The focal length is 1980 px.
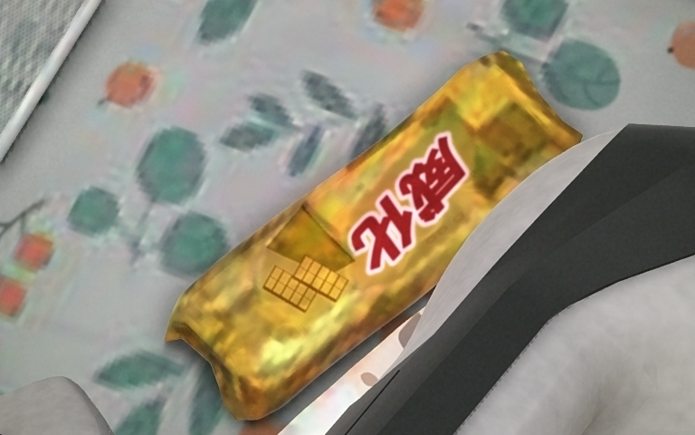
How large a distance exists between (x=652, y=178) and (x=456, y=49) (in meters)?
0.50

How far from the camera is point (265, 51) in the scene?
2.971 feet

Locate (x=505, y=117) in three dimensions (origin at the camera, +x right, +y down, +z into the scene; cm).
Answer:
(6.9, -4.4, 86.9)

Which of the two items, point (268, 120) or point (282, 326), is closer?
point (282, 326)

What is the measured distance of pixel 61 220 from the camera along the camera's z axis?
0.88 meters

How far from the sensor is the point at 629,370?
0.40m

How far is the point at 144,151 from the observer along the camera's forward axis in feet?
2.92

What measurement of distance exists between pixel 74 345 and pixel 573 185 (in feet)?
1.55

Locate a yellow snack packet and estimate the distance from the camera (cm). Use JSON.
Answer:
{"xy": [326, 240], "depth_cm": 84.5}

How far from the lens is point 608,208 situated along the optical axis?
40.6cm

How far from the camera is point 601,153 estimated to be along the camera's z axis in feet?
1.40

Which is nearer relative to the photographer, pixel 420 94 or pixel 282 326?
pixel 282 326

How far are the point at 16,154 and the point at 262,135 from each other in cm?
11.1

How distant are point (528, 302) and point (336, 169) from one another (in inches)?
19.76

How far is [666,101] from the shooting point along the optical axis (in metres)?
0.89

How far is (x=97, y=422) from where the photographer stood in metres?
0.58

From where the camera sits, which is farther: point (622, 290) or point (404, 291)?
point (404, 291)

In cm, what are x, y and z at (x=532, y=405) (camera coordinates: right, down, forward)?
(3.4, 3.5, 36.6)
